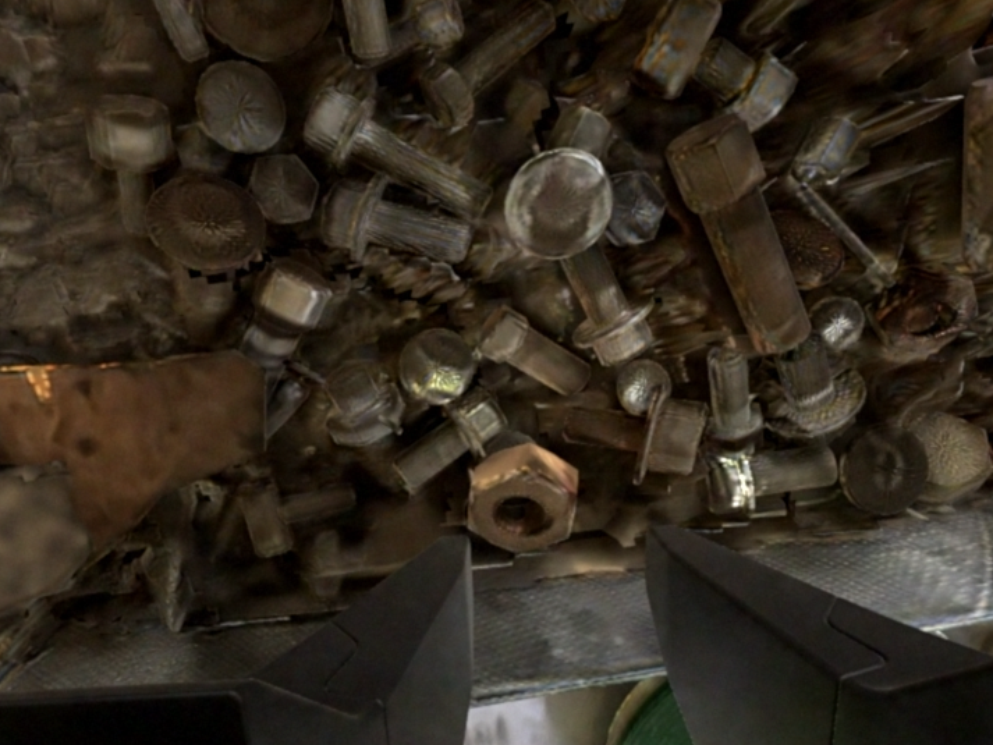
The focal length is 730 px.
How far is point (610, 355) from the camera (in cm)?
13.1
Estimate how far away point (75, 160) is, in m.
0.122
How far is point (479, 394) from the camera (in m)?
0.137
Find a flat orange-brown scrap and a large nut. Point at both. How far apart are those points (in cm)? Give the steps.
Flat orange-brown scrap: at (146, 412), depth ≈ 13.2 cm
Large nut: at (496, 474), depth ≈ 13.2 cm
Offset across the image ≈ 6.4 cm
Depth offset = 13.2 − 13.2 = 0.0 cm
Distance = √(offset across the image² + depth offset²) = √(6.4² + 0.0²) = 6.4 cm
